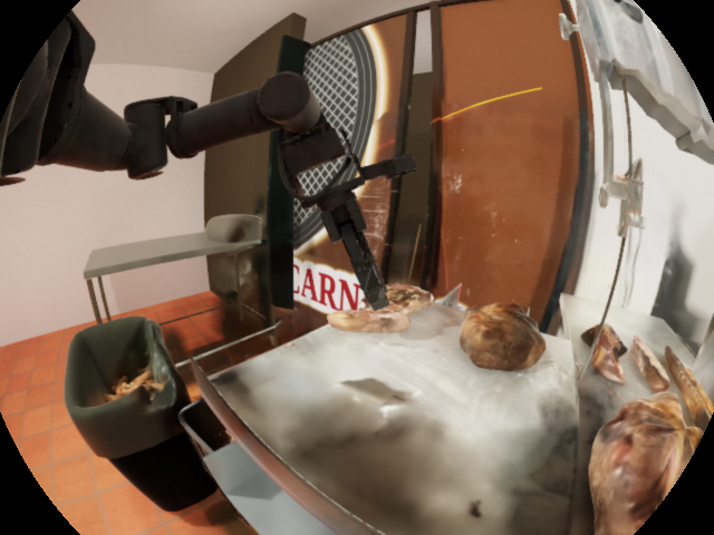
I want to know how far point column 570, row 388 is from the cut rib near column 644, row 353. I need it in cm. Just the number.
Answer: 20.8
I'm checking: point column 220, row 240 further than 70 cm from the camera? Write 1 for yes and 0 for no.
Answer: 1
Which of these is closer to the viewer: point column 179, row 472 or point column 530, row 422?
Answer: point column 530, row 422
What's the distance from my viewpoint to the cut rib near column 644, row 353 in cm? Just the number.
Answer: 24.8
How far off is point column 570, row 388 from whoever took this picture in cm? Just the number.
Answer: 25.8
